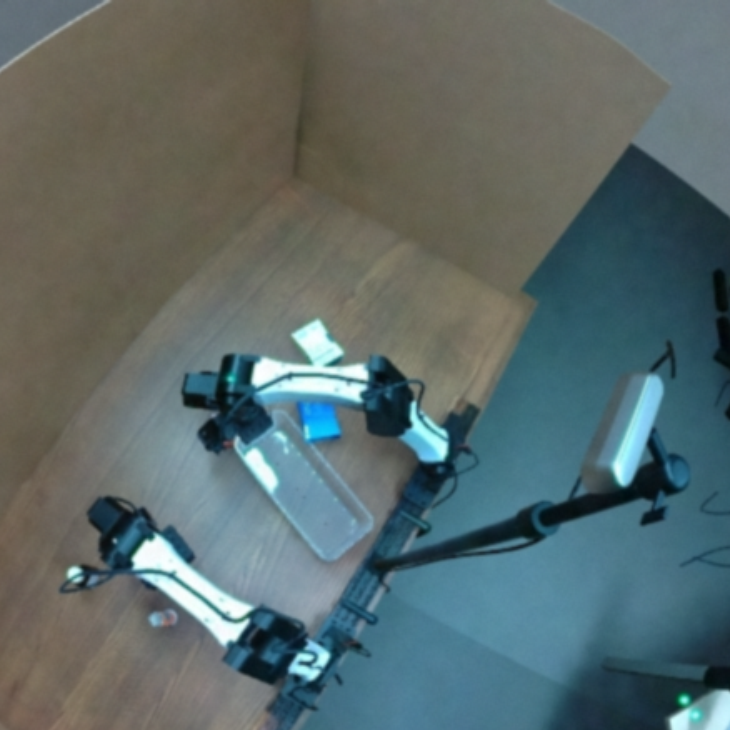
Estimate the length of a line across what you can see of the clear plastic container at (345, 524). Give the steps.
True size ≈ 13.8 cm
Edges: (276, 506), (328, 464)
Size in the image = √((328 - 276)² + (506 - 464)²) = 67 px
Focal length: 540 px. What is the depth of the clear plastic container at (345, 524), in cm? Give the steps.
Depth = focal length · true size / size in the image = 540 · 13.8 / 67 = 111.2 cm
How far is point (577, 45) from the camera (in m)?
0.786
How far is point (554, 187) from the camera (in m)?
1.087
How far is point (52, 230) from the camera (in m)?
0.737
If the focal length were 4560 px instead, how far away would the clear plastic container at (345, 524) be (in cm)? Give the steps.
Depth = focal length · true size / size in the image = 4560 · 13.8 / 67 = 939.2 cm
